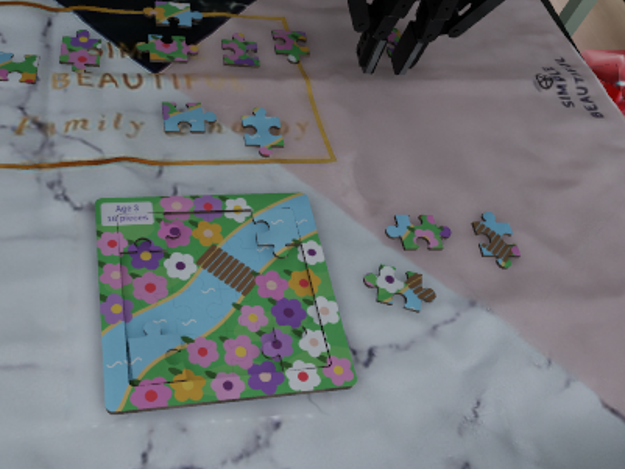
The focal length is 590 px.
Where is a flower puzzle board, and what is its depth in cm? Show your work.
Position in the image: (203, 293)
Endpoints: (99, 306), (335, 294)
Apparent size = sqrt((335 - 99)^2 + (306 - 294)^2) = 236 px
Actual size: about 14.8 cm
Depth = focal length * actual size / apparent size = 590 * 14.8 / 236 = 37.0 cm
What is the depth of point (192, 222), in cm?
40.0
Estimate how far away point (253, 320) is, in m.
0.370
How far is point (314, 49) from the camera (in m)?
0.520
